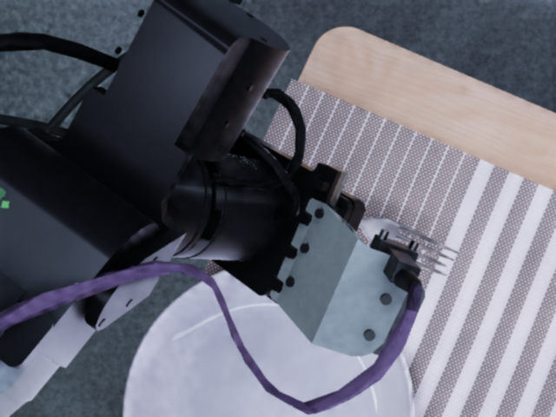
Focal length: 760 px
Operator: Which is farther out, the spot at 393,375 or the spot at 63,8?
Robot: The spot at 63,8
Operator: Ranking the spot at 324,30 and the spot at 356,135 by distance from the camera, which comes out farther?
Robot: The spot at 324,30
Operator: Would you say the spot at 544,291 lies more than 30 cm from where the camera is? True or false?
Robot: True
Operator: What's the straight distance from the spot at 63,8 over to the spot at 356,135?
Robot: About 82.2 cm
